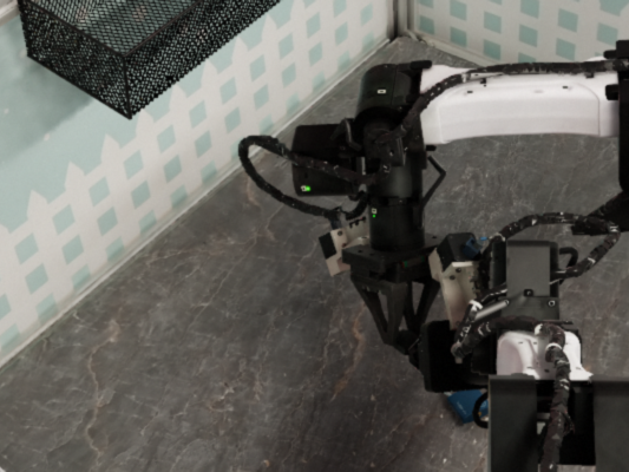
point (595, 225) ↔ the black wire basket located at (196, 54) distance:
0.43 m
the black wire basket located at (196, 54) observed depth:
1.25 m
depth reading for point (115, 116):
1.47 m
